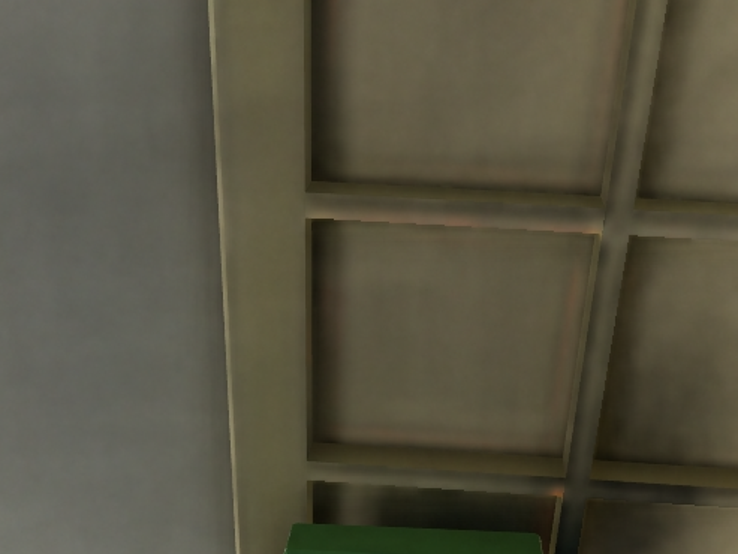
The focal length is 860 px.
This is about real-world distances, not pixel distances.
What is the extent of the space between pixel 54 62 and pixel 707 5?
5.9 cm

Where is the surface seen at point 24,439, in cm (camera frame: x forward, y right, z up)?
(10.1, -3.9, -1.9)

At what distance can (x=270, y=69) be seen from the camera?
0.245 feet

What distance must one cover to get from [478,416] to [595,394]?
0.013m

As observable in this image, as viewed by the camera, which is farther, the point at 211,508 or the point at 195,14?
the point at 211,508

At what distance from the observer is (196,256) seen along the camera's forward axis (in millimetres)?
89

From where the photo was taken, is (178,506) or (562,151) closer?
(562,151)

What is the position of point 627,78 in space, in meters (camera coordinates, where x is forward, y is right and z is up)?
(0.071, 0.022, 0.017)

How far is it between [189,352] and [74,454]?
0.020 meters

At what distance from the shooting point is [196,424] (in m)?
0.098

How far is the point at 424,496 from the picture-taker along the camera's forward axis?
0.095m

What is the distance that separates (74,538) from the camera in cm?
10.6

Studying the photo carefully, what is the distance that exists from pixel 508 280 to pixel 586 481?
0.076 ft

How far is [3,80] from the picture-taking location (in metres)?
0.084

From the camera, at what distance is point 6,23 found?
8.2 centimetres

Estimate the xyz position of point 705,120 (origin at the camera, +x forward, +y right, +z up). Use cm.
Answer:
(7.5, 3.0, 1.4)

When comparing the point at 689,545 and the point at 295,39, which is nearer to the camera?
the point at 295,39

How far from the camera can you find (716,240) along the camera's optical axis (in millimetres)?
80

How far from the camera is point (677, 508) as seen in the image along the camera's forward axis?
92mm
